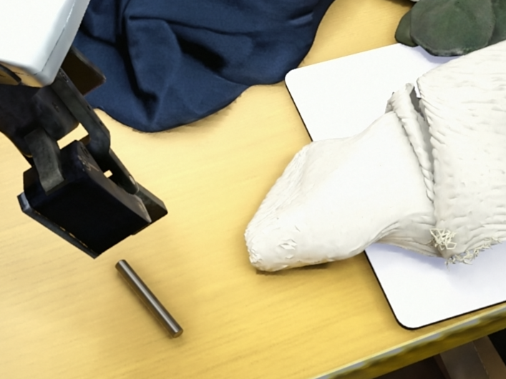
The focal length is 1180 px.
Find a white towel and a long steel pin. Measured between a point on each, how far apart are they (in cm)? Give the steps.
White towel: pixel (469, 167), depth ≈ 67.3 cm
Long steel pin: pixel (154, 307), depth ≈ 69.0 cm
Gap across the image ≈ 19.7 cm
Depth gap = 69.0 - 67.3 = 1.7 cm
Total distance = √(gap across the image² + depth gap²) = √(19.7² + 1.7²) = 19.8 cm
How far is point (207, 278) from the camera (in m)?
0.71
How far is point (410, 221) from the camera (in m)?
0.69
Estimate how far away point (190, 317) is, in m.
0.70
